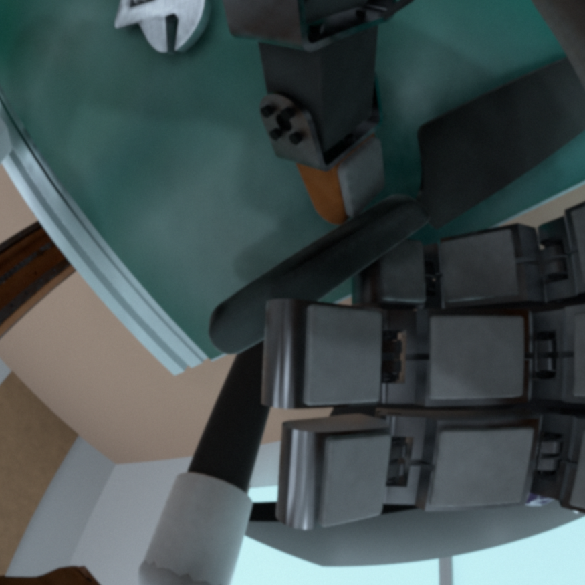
Q: So is the spot at pixel (524, 179) further from the camera than 20 cm, would you say? Write 1 for yes and 0 for no.
A: 0
Q: I'd like the distance from the camera to the spot at pixel (509, 399). [centimetres] Just the number.
A: 8.1
Q: Give the depth of the kitchen knife at (480, 160) relative to the camera. [centimetres] Just the number.
A: 9.7
Q: What's the depth of the spot at pixel (363, 445) in this frame, in centimetres? Just the number.
A: 7.5
